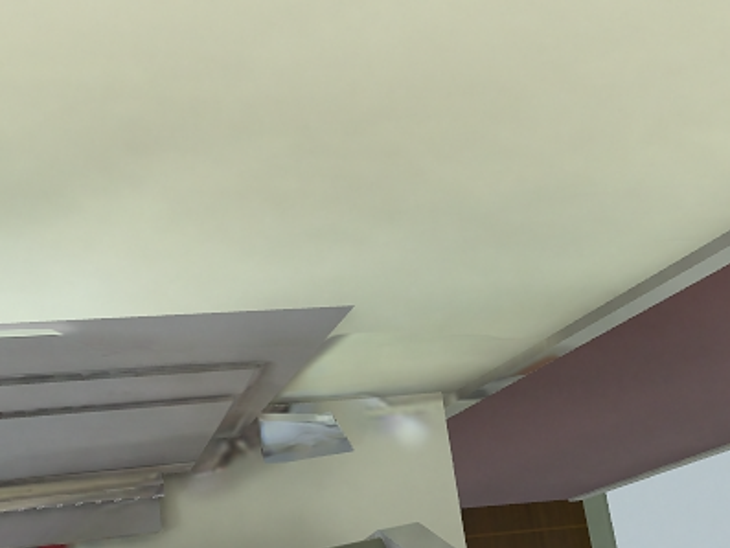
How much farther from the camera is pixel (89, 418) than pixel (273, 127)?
45.7 cm.
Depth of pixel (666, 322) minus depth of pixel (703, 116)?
50.7 cm.
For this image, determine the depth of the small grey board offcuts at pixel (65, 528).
124.5 cm.
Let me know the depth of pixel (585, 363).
142.3 cm.
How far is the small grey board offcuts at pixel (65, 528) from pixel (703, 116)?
80.4 cm.
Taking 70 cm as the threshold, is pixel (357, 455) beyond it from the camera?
Yes.
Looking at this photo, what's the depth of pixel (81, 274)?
87.0 cm.
